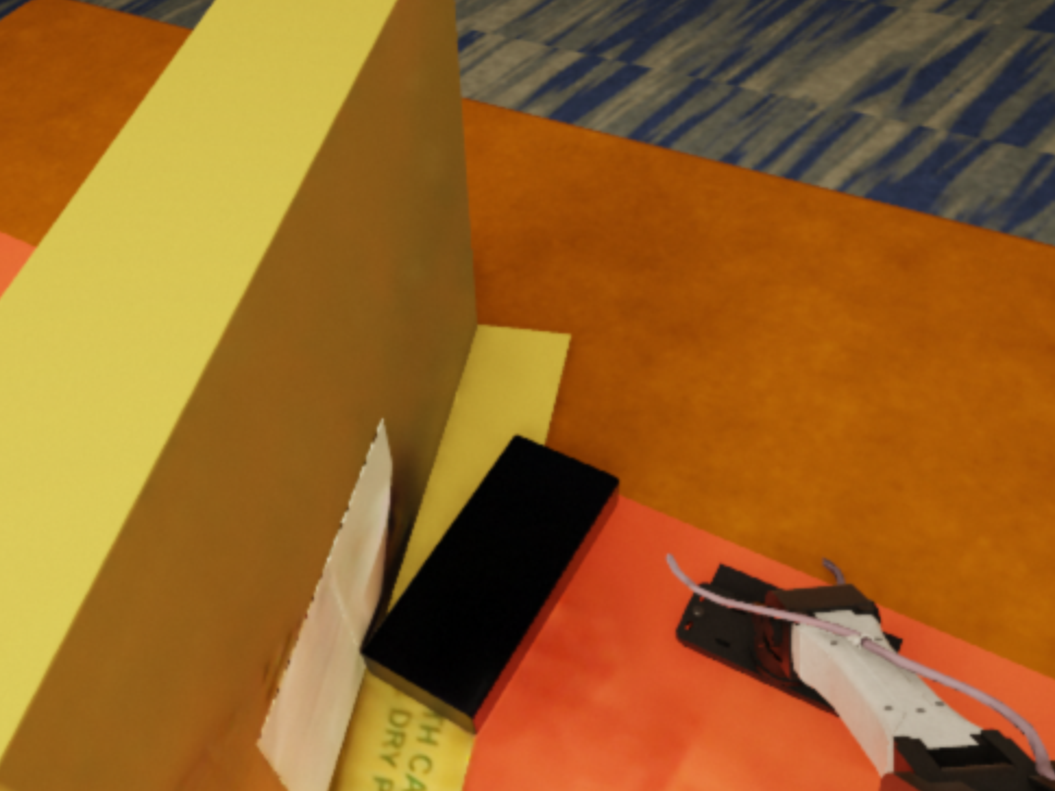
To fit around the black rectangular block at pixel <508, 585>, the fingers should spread fourteen centimetres.
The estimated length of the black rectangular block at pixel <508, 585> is thirty centimetres.
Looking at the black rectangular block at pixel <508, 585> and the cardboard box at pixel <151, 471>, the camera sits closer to the cardboard box.
